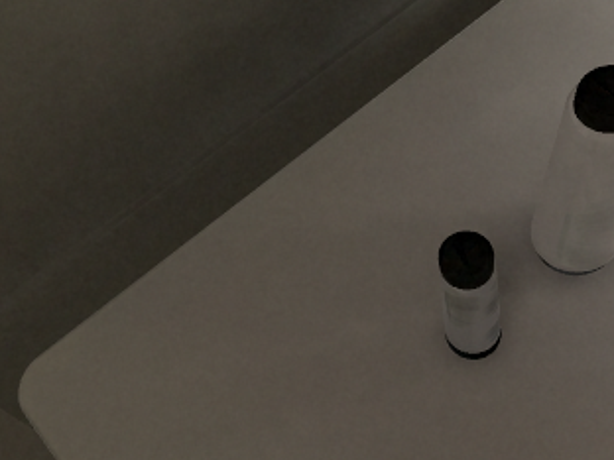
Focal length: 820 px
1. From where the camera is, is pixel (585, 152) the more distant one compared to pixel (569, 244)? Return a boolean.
false
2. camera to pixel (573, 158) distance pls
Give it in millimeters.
517mm
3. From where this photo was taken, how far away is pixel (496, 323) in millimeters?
574mm
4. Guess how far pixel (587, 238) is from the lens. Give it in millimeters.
577mm
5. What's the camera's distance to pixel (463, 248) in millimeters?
511mm
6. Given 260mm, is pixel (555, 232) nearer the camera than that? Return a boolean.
false
